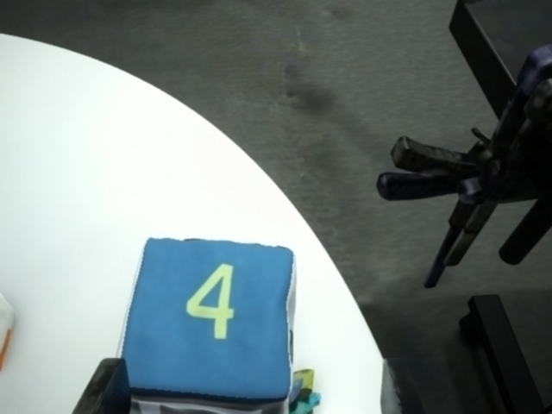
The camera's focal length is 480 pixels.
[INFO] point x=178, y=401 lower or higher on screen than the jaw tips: lower
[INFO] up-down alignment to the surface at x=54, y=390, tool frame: down: 3 in
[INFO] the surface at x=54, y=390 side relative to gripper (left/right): left
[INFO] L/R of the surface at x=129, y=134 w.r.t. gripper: left
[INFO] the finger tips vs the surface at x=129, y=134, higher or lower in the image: lower
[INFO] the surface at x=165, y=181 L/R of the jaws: left
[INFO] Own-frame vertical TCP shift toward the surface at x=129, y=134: up
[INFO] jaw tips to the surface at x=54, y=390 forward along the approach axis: 3 in
